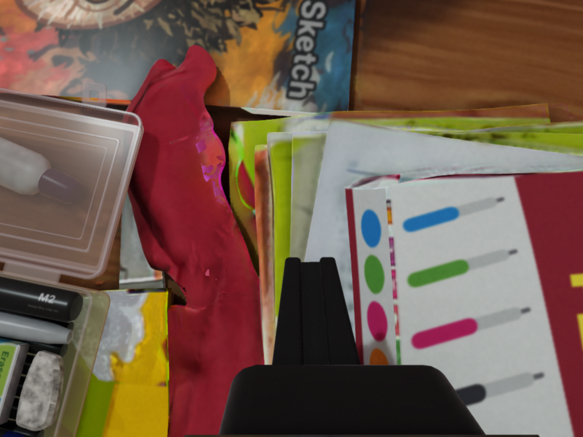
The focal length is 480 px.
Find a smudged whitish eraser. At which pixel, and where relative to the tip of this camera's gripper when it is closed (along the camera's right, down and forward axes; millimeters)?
[49, 382], offset (-115, 53, 80)

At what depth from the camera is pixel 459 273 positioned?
0.547 feet

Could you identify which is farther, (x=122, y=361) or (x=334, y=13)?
(x=334, y=13)

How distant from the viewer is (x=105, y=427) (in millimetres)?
230

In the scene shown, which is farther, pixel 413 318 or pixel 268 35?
pixel 268 35

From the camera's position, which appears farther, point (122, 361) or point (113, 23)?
point (113, 23)

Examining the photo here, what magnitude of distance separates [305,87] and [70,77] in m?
0.133

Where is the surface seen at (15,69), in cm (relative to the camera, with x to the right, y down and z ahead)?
(-15.6, -8.4, 26.9)

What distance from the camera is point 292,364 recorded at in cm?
9.8

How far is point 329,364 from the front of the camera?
9.9 centimetres

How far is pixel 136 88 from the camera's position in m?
0.268

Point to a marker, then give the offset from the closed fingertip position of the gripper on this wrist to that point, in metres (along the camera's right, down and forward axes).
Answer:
(6,324), offset (-0.136, 0.028, 0.083)

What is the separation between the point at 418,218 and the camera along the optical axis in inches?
6.63

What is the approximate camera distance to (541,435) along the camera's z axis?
0.156 m

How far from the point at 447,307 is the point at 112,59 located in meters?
0.224

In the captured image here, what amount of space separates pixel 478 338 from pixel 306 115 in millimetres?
141

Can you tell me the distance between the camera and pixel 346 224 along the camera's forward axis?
194 mm

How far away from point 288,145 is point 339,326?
12.6 cm

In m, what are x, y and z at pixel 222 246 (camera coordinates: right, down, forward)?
(-0.034, 0.013, 0.230)
